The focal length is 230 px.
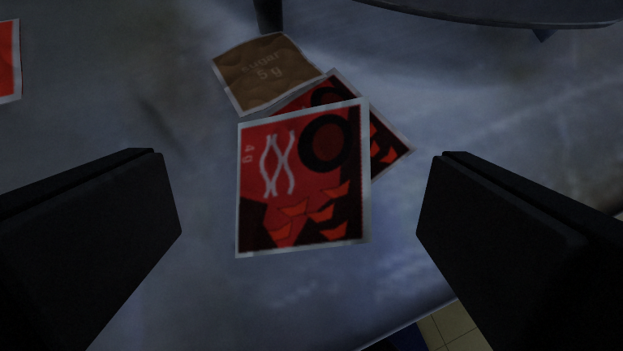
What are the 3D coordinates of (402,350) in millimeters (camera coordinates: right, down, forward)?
(291, 557, 734)

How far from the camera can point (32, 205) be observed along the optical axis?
0.117 feet

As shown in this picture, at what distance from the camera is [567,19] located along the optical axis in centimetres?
9.0

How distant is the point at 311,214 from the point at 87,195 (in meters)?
0.067

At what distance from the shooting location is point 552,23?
91 mm

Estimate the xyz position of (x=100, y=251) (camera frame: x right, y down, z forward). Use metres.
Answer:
(-0.040, 0.015, 0.044)

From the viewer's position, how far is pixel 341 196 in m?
0.096

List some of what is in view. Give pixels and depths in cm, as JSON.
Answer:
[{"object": "brown packet", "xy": [245, 63], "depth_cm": 11.7}, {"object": "red packet", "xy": [313, 189], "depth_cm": 9.6}]

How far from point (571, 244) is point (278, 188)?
8.1cm

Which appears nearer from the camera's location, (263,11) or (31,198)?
(31,198)

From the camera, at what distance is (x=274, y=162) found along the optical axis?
0.099 metres

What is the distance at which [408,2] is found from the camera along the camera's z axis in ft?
0.293

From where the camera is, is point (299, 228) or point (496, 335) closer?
point (496, 335)

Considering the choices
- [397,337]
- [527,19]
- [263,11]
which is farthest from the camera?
[397,337]

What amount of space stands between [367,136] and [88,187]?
93 mm

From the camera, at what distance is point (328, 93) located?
11.6 centimetres

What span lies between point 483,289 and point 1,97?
0.656 feet

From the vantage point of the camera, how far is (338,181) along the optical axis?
97 millimetres
